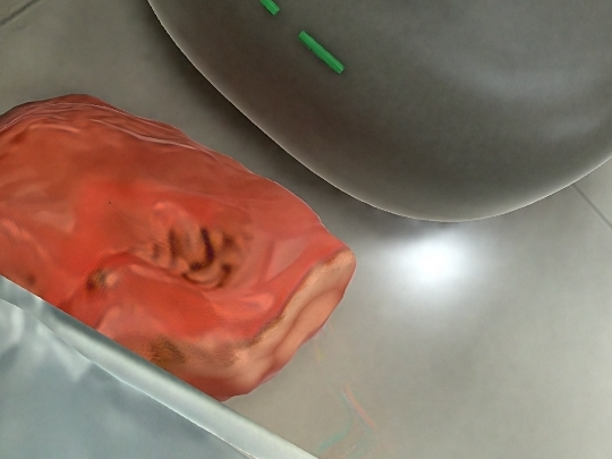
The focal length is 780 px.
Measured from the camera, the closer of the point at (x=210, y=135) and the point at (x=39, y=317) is the point at (x=39, y=317).
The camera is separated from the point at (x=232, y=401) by 772 millimeters.
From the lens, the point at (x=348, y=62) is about 591 millimeters away.
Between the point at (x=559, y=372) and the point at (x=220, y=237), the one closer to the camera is the point at (x=220, y=237).
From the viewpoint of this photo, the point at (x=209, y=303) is 619 millimeters away.
